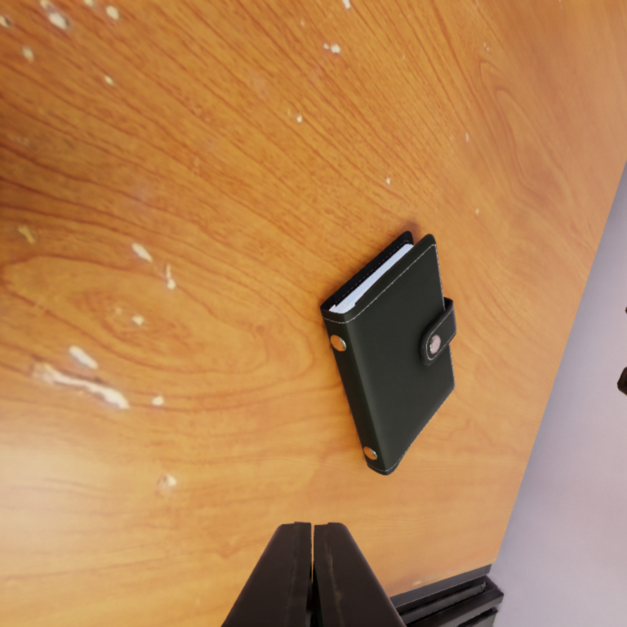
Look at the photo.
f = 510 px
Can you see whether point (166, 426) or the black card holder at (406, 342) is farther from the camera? the black card holder at (406, 342)
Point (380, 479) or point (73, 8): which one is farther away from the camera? point (380, 479)
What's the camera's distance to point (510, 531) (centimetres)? 56.2 cm
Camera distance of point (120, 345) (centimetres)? 15.9 cm
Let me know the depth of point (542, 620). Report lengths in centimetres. 52.4 cm
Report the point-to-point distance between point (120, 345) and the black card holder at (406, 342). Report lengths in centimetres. 13.9 cm
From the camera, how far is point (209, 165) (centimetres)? 16.8 cm
